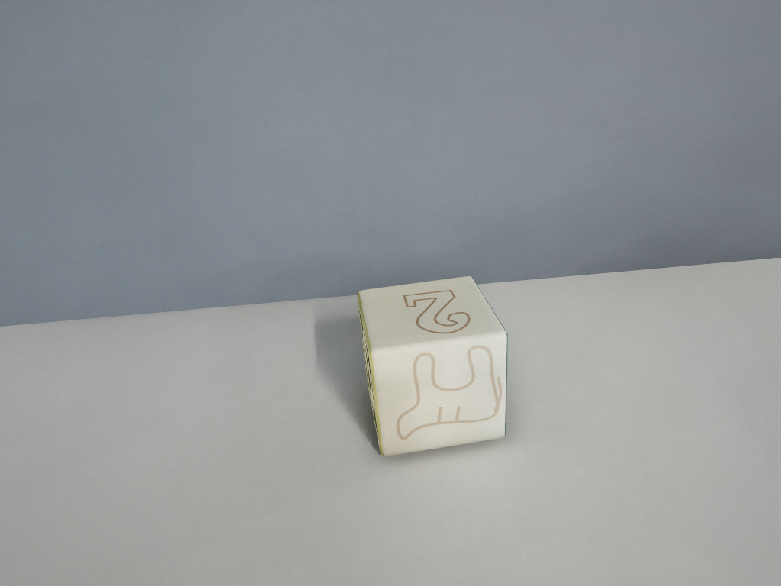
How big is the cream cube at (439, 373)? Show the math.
Physical size ≈ 4.1 cm
Endpoints: (427, 281), (449, 446)
Size in the image = sqrt((449 - 427)^2 + (446 - 281)^2) = 166 px
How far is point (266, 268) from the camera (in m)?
0.205
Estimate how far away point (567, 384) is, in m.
0.156
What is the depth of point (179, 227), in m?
0.196
